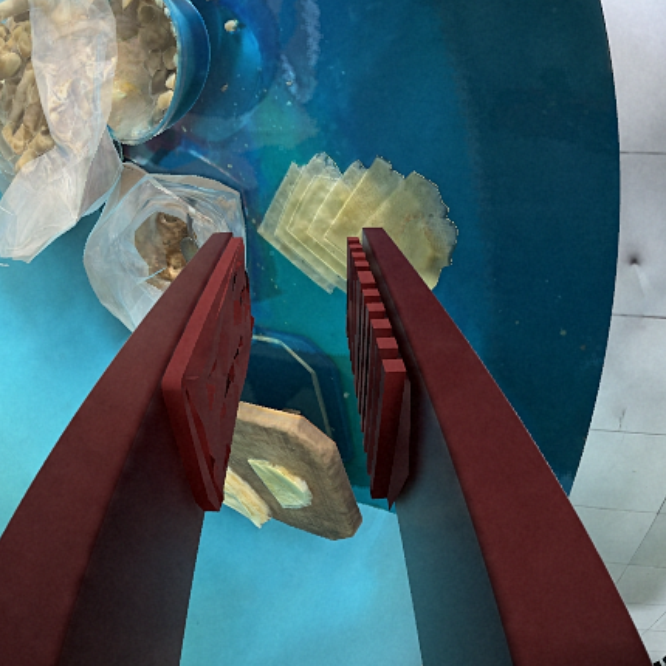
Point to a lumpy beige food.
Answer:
[3, 64]

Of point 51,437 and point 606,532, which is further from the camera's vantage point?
point 606,532

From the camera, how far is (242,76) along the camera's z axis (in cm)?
23.3

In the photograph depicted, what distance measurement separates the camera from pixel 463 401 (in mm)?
32

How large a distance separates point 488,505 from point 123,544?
25mm

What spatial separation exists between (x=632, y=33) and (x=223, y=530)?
4.154 feet

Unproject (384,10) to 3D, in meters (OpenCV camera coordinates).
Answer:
(0.030, -0.172, 0.172)

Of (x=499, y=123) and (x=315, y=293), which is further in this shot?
(x=315, y=293)

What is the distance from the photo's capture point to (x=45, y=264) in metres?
0.393

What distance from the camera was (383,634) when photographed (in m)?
1.457

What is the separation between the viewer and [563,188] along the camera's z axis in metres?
0.183

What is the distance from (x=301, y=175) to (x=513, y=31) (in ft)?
0.519

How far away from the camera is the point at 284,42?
0.207 metres

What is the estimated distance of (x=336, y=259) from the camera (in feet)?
0.913

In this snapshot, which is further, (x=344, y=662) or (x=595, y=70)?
(x=344, y=662)

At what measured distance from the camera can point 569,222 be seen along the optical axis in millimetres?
191

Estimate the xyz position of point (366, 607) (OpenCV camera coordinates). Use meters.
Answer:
(0.129, 0.987, 1.255)

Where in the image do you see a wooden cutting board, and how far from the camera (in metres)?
[276,439], 0.343 metres

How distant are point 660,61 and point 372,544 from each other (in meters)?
1.529
